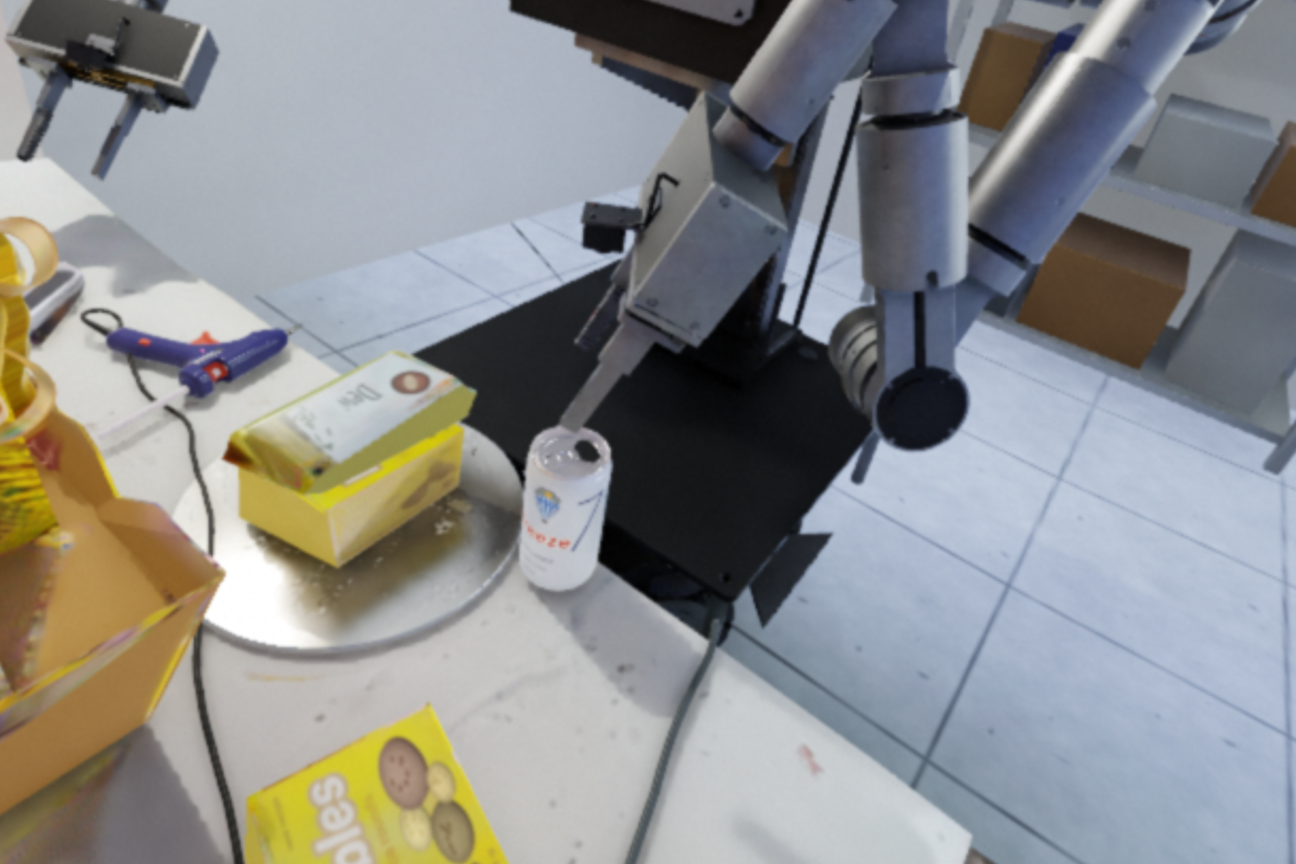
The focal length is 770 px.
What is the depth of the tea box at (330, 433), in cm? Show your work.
Physical span: about 14.5 cm
Edges: (255, 474), (448, 372)
Span in pixels = sqrt((448 - 255)^2 + (474 - 372)^2) = 218 px
Distance from the camera = focal length * physical span / span in pixels = 770 * 14.5 / 218 = 51.2 cm
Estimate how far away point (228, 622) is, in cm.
49.3
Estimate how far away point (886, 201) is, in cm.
41.8
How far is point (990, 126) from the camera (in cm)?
187.8
